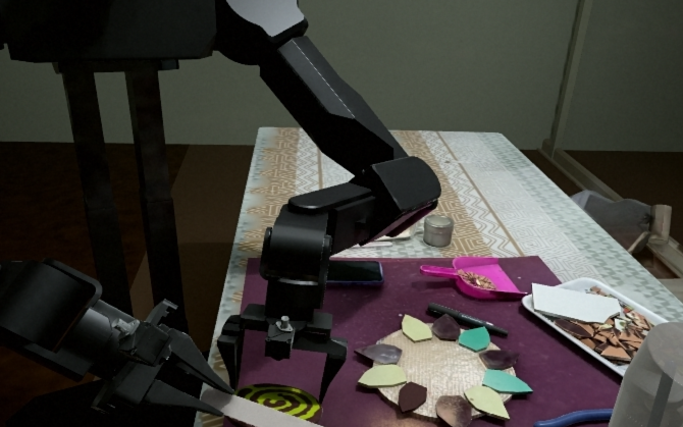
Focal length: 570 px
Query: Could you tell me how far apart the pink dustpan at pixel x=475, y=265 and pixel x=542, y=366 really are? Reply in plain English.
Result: The segment joining the pink dustpan at pixel x=475, y=265 and pixel x=542, y=366 has a length of 30.0 centimeters.
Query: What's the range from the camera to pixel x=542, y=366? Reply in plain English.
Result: The depth of pixel x=542, y=366 is 82.7 centimeters.
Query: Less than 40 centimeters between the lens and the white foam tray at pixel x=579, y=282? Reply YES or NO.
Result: NO
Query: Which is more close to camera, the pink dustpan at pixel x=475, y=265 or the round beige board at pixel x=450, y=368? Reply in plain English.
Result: Between the pink dustpan at pixel x=475, y=265 and the round beige board at pixel x=450, y=368, the one that comes first in depth is the round beige board.
